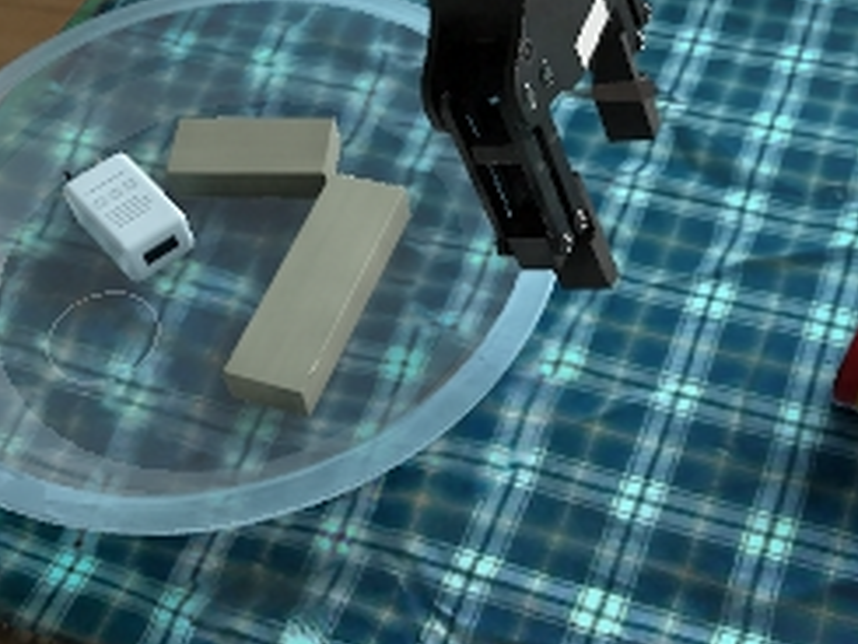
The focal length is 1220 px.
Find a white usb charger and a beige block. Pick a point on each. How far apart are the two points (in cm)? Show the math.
White usb charger: at (134, 215), depth: about 41.2 cm
Beige block: at (334, 246), depth: about 40.2 cm
Difference in the image plane: about 6.9 cm
Depth difference = 41.2 - 40.2 = 1.0 cm
Distance = sqrt(difference in the image plane^2 + depth difference^2) = sqrt(6.9^2 + 1.0^2) = 7.0 cm
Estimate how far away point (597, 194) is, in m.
0.423
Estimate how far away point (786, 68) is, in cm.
44.5
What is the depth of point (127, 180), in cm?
42.1
